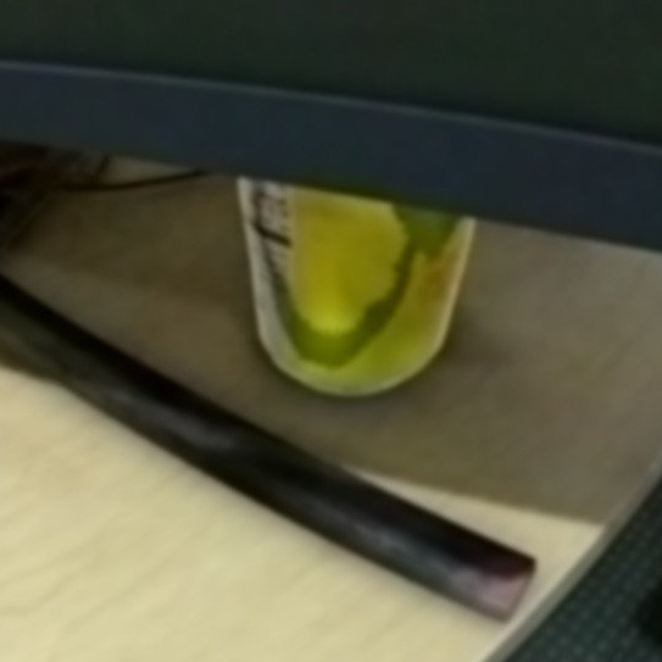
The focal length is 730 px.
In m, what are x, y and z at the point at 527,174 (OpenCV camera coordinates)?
(0.027, -0.020, 0.096)

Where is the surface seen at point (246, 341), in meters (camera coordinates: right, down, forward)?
(-0.032, 0.004, 0.277)

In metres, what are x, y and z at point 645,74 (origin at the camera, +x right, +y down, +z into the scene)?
(0.043, -0.032, 0.086)

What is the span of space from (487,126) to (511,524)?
149 mm

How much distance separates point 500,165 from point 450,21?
2.1 cm

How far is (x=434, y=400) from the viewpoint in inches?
9.96

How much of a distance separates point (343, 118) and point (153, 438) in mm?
158

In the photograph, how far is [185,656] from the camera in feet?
0.580

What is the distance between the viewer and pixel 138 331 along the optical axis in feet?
0.922

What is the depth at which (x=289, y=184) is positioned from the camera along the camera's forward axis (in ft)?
0.354

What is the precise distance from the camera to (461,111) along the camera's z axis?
9.7 cm

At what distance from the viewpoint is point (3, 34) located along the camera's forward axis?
4.40 inches

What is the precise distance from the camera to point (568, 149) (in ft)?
0.302

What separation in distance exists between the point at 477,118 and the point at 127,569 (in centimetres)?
16.0

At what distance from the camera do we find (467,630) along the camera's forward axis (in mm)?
184

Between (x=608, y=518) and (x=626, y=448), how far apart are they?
0.031 m

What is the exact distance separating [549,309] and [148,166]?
236 mm

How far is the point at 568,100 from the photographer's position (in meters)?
0.092
